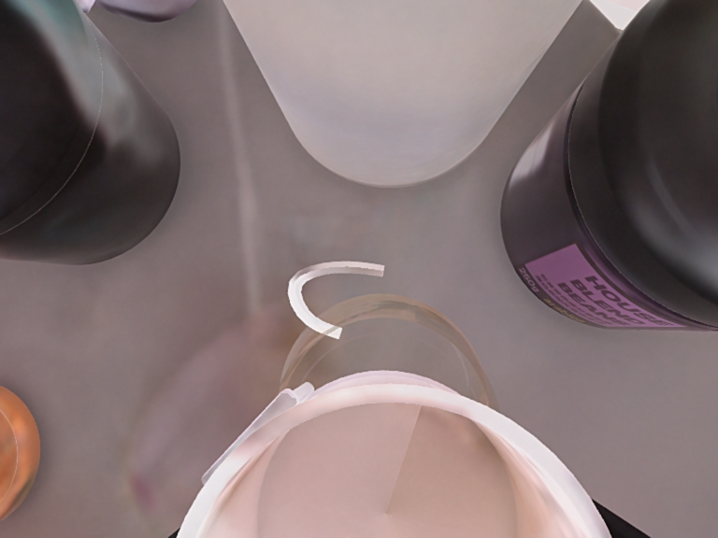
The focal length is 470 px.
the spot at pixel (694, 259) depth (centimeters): 11.7
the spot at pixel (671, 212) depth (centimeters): 11.5
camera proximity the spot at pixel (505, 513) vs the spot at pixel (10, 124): spot at pixel (505, 513)
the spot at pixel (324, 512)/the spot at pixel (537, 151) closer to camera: spot at pixel (324, 512)
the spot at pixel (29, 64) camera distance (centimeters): 14.3
